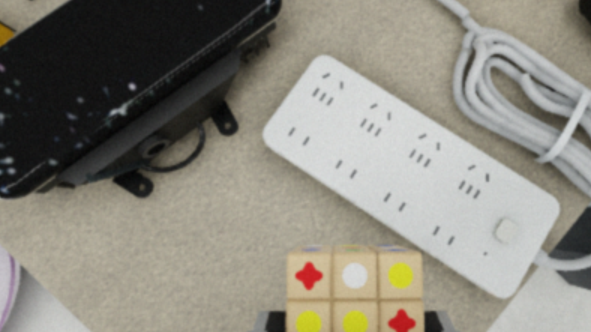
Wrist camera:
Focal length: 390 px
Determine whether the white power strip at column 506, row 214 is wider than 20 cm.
Nope.
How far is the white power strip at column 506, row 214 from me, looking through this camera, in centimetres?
Looks like 28.3 cm.
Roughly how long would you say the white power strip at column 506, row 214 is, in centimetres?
Around 22.8 cm long.
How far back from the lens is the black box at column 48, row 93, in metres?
About 0.251 m from the camera.
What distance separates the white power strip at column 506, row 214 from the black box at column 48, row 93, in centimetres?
Looks like 32.2 cm.
